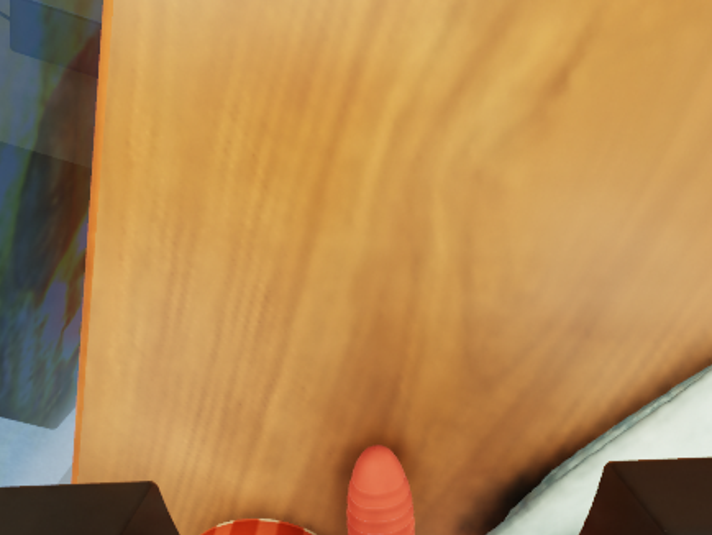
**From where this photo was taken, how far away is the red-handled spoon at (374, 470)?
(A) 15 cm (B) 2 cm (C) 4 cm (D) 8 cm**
(A)

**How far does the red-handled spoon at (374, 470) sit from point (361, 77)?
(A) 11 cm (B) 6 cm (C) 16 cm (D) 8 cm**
(A)

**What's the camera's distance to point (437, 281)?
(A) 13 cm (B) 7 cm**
(A)

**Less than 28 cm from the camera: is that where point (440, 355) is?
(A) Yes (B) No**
(A)

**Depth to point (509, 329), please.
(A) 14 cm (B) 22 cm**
(A)

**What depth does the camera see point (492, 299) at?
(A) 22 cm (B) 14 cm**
(B)

